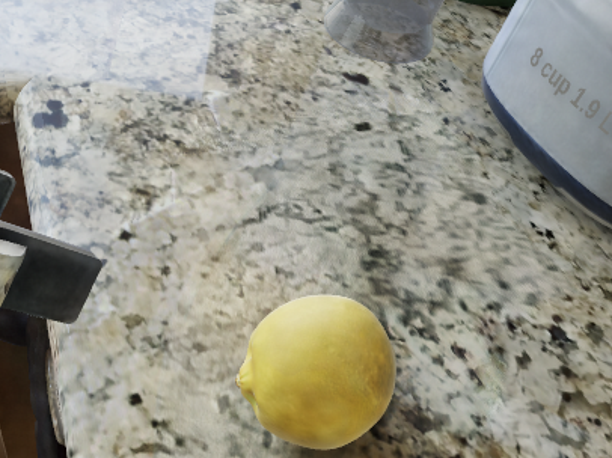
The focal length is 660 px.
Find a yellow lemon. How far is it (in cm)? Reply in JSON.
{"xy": [297, 392], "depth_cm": 24.7}
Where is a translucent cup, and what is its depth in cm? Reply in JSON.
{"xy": [373, 9], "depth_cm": 48.1}
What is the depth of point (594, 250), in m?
0.40
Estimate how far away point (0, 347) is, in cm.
68.3
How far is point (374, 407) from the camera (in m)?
0.26
